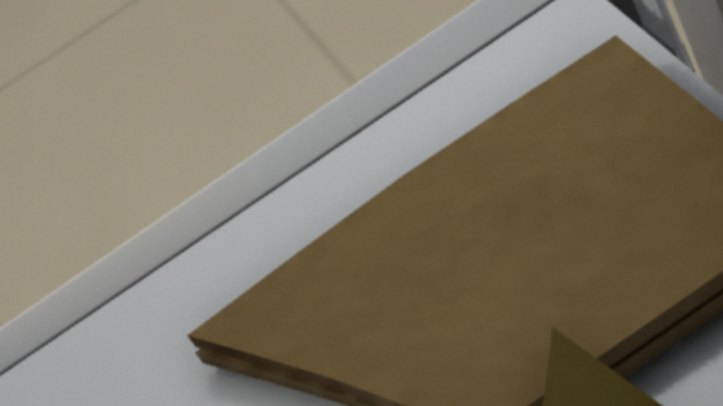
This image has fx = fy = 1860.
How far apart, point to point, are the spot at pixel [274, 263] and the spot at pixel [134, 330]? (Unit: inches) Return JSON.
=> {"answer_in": 1.3}
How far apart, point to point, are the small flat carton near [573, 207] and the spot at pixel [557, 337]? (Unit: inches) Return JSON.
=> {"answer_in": 2.1}
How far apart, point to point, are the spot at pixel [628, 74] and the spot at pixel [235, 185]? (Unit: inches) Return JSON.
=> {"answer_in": 3.6}
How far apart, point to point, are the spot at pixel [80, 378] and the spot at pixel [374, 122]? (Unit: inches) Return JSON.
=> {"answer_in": 3.2}
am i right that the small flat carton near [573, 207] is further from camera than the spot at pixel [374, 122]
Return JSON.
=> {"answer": false}
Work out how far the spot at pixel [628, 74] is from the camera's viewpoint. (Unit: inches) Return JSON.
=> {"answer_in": 13.9}
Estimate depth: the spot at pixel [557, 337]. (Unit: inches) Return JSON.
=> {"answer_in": 11.2}
